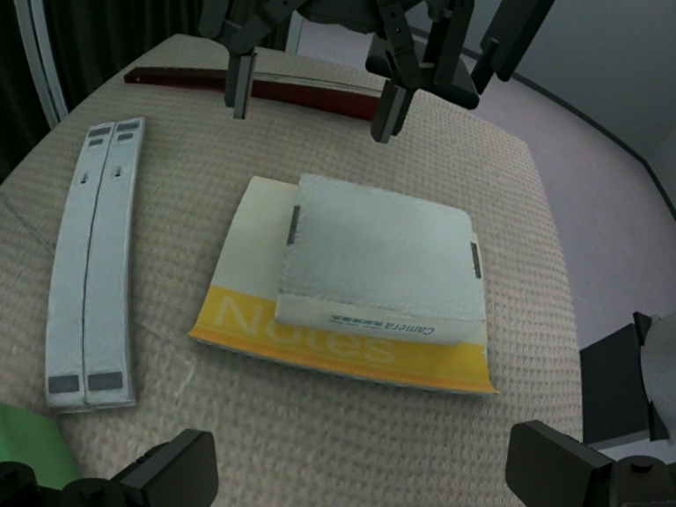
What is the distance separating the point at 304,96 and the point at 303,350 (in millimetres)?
272

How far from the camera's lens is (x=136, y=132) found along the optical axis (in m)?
0.258

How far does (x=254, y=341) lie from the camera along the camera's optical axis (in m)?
0.194

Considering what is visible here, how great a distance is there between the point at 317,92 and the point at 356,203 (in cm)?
18.8

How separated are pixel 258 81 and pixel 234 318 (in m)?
0.259

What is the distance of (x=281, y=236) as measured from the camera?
0.236 metres

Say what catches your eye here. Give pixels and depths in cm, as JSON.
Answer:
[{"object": "folded long grey stand", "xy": [79, 301], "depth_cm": 16.9}, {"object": "white cardboard box", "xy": [367, 232], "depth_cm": 20.8}, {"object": "dark red folded fan", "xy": [348, 95], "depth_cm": 33.9}]

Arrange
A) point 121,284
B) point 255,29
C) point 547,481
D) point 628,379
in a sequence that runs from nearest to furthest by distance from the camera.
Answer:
point 547,481 → point 255,29 → point 121,284 → point 628,379

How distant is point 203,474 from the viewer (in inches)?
2.71

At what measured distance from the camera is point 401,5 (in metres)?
0.140

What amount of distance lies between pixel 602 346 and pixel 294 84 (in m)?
0.511

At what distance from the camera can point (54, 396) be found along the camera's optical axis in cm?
13.4

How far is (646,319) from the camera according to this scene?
30.9cm

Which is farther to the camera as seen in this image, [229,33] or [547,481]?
[229,33]

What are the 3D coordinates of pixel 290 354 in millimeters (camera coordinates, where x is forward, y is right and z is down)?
(193, -29, 60)

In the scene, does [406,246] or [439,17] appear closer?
[439,17]

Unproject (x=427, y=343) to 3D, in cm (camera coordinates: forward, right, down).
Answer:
(22.6, 6.3, 6.4)

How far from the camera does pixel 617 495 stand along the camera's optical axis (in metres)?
0.031
